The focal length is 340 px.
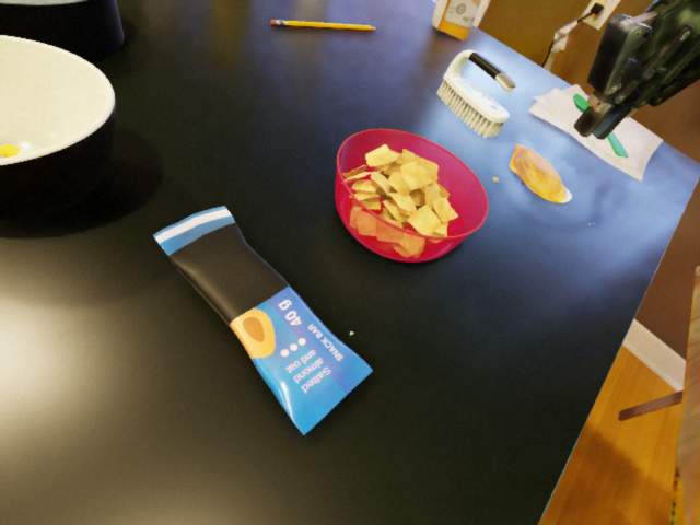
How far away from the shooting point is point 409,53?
52.7 centimetres

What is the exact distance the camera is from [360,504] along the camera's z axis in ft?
0.51

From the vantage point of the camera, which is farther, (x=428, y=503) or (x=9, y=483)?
(x=428, y=503)

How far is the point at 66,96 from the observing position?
209 mm

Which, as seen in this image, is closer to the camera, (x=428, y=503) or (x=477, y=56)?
(x=428, y=503)

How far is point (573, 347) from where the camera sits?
25.0cm

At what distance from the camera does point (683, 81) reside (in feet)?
1.08

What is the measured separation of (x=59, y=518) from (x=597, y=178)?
22.35 inches

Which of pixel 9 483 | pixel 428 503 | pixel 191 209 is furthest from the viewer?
pixel 191 209

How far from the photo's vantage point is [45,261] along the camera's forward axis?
0.18m

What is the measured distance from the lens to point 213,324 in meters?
0.19

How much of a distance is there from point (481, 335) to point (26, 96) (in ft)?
1.08

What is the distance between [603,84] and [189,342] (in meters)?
0.41

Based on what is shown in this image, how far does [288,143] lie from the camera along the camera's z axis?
307 mm

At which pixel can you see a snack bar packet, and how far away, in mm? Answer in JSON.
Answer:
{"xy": [318, 357], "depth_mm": 180}

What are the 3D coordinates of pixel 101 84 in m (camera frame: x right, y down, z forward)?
(-0.143, -0.102, 0.193)

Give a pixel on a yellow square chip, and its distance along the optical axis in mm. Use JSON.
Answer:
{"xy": [432, 222], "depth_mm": 254}

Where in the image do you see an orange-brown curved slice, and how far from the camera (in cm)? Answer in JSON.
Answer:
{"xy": [535, 179], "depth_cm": 37.3}

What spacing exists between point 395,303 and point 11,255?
0.733 feet

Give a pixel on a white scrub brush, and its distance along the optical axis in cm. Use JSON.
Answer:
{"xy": [483, 108], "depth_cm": 40.1}

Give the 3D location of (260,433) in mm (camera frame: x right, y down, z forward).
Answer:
(-43, 83, 163)
